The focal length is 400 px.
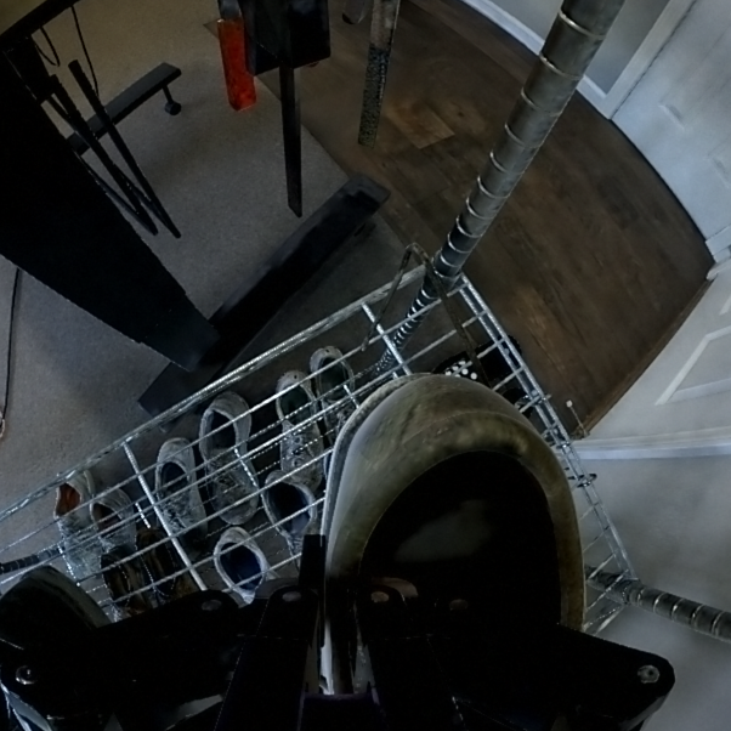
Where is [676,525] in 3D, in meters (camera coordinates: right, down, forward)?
(0.392, 0.199, 0.373)

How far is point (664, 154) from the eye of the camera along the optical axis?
3.623ft

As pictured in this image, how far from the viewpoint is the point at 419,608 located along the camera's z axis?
0.293ft

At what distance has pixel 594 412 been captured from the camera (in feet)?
3.117

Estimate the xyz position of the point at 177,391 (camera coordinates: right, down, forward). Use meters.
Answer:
(-0.344, 0.050, 0.687)

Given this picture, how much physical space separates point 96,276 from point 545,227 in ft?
3.676

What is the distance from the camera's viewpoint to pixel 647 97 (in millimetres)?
1006

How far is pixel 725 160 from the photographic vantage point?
2.899ft

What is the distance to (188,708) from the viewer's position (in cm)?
6.4

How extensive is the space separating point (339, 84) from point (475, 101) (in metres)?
0.465

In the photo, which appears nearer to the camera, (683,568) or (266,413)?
(683,568)

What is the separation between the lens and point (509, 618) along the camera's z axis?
75 mm

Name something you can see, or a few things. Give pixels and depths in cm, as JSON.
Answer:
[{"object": "wire shoe rack", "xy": [380, 369], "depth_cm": 77.0}]

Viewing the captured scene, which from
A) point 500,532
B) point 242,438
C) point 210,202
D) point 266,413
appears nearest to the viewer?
point 500,532

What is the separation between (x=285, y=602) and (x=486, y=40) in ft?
6.191

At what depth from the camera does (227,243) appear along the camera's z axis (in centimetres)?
94.7

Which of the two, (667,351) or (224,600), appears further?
(667,351)

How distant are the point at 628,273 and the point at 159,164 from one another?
57.66 inches
